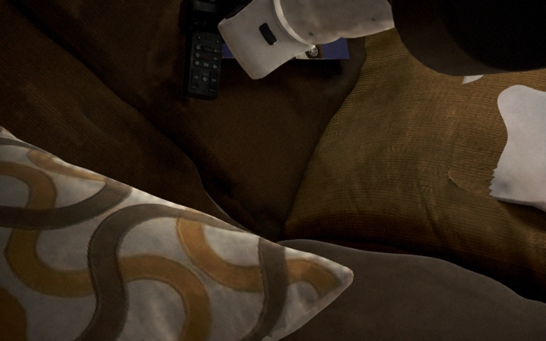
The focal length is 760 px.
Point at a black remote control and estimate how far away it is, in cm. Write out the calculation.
Position in the image: (198, 54)
Edges: (183, 64), (220, 67)
Span in pixels = sqrt((220 - 183)**2 + (67 - 64)**2) = 37 px
Actual span ~ 4.5 cm
Distance = focal length * actual span / span in pixels = 760 * 4.5 / 37 = 92.4 cm
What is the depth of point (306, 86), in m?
1.068
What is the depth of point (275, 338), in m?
0.580
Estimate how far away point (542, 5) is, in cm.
12.5
